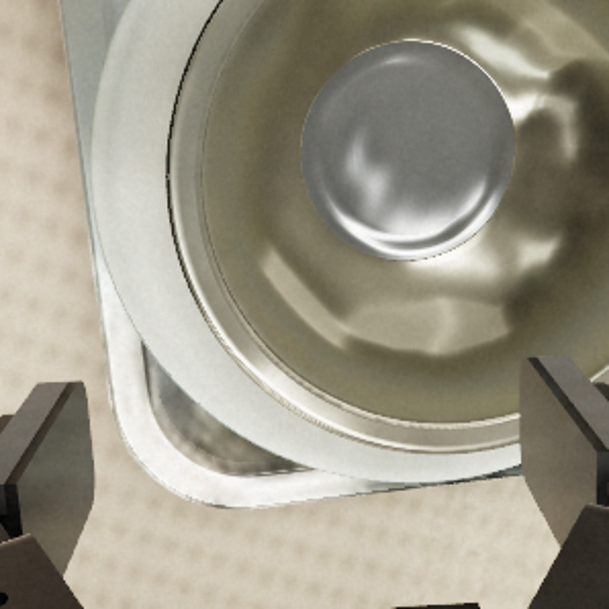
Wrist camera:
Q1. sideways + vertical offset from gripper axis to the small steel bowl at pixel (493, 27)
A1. right: 5.4 centimetres, up: 6.4 centimetres

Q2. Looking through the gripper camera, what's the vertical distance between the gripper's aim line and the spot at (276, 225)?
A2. up: 1.0 centimetres

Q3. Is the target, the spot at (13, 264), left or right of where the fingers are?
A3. left

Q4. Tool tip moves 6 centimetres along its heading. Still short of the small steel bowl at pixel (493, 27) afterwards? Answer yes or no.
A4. yes

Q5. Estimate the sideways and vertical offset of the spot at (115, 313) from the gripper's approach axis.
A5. left: 4.9 centimetres, down: 1.1 centimetres

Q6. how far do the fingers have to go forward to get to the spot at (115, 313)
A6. 9.4 centimetres

